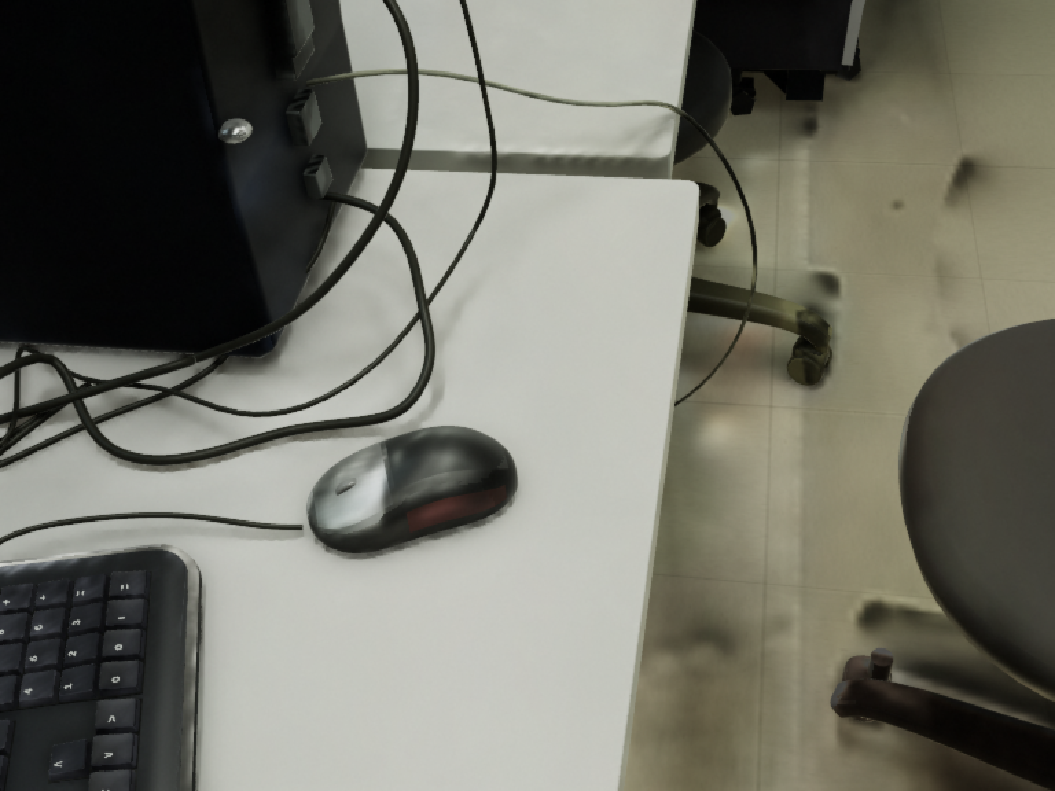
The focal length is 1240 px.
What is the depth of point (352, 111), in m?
0.91
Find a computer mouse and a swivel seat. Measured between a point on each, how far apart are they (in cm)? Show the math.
Computer mouse: at (412, 497), depth ≈ 66.5 cm
Swivel seat: at (812, 326), depth ≈ 167.0 cm
Difference in the image plane ≈ 46.9 cm
Depth difference = 167.0 − 66.5 = 100.5 cm
Distance = √(difference in the image plane² + depth difference²) = √(46.9² + 100.5²) = 110.9 cm
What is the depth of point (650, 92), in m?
1.00
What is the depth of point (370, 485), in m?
0.67
